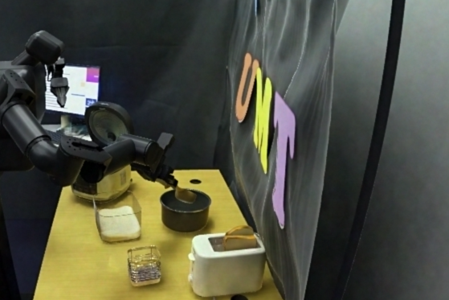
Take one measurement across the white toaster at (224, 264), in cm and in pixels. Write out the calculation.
Real size: about 23.2 cm
Opposite edges: (190, 265), (264, 264)
Apparent size = sqrt((264 - 190)^2 + (265 - 264)^2) = 74 px
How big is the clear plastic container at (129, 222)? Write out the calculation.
Real size: about 17.9 cm
Opposite edges: (95, 218), (141, 213)
Apparent size = sqrt((141 - 95)^2 + (218 - 213)^2) = 46 px
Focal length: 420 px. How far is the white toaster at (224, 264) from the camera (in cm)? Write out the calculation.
Distance from the camera = focal length * real size / apparent size = 420 * 23.2 / 74 = 131.7 cm
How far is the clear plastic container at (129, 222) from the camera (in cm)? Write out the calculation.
Distance from the camera = focal length * real size / apparent size = 420 * 17.9 / 46 = 163.4 cm
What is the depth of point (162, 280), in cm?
138.7
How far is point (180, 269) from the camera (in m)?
1.441
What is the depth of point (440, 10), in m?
1.015
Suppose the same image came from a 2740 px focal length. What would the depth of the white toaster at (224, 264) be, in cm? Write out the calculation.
Distance from the camera = focal length * real size / apparent size = 2740 * 23.2 / 74 = 859.0 cm
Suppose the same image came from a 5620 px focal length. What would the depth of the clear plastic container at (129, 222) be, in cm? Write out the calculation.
Distance from the camera = focal length * real size / apparent size = 5620 * 17.9 / 46 = 2186.9 cm
